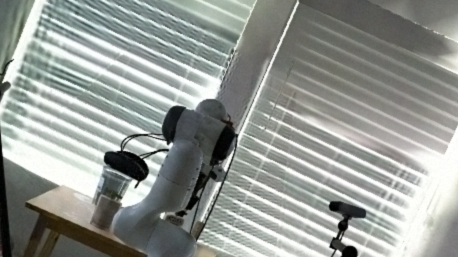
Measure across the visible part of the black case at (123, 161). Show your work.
Physical size ≈ 15.3 cm
Opposite edges: (111, 151), (144, 179)
Apparent size = √((144 − 111)² + (179 − 151)²) = 43 px
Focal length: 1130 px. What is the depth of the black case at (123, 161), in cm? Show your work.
Depth = focal length × physical size / apparent size = 1130 × 15.3 / 43 = 402.1 cm
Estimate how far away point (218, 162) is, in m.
3.644
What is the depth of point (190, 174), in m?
3.179
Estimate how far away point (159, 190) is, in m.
3.193
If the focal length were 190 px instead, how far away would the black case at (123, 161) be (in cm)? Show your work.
Depth = focal length × physical size / apparent size = 190 × 15.3 / 43 = 67.6 cm
